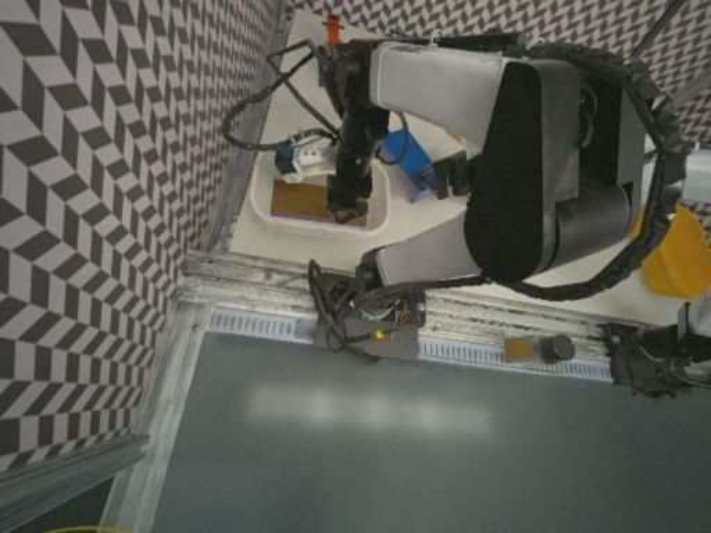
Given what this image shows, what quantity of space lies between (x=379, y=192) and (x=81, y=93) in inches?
18.32

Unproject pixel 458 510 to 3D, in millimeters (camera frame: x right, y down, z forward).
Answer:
(161, 379, 488)

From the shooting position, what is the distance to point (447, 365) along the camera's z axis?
0.57m

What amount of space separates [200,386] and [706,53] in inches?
57.46

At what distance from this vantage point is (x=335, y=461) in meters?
0.47

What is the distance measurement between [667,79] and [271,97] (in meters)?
1.15

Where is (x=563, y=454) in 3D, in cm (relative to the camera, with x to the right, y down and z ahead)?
(36.9, 33.5, 55.9)

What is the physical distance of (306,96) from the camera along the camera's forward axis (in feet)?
2.33

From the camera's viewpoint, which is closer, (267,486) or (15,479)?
(15,479)

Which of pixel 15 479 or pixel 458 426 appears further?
pixel 458 426

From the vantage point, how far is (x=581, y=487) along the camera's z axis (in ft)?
1.79

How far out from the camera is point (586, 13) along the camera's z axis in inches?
31.38

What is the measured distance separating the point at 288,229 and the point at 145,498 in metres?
0.42

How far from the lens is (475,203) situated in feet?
0.69

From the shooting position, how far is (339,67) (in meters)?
0.34

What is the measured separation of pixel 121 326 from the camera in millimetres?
355

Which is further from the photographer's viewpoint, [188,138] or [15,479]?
[188,138]
